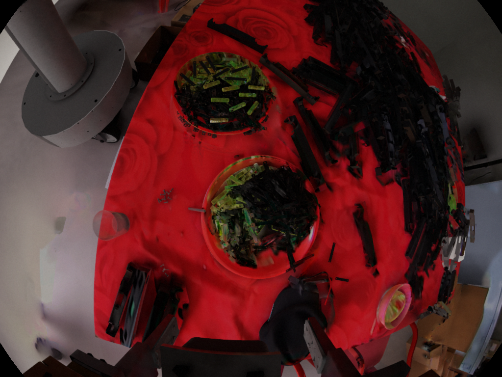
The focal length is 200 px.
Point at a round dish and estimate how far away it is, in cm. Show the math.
Location: (271, 216)
Edges: (252, 278), (267, 155)
Size in pixels = sqrt((267 - 252)**2 + (278 - 155)**2) = 124 px
Real size ~ 26.6 cm
Distance = focal length * real size / size in pixels = 200 * 26.6 / 124 = 42.9 cm
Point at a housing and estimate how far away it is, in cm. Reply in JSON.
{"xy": [128, 277], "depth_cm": 33.9}
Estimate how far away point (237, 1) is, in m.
0.52
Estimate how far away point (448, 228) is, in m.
0.72
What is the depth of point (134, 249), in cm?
36.5
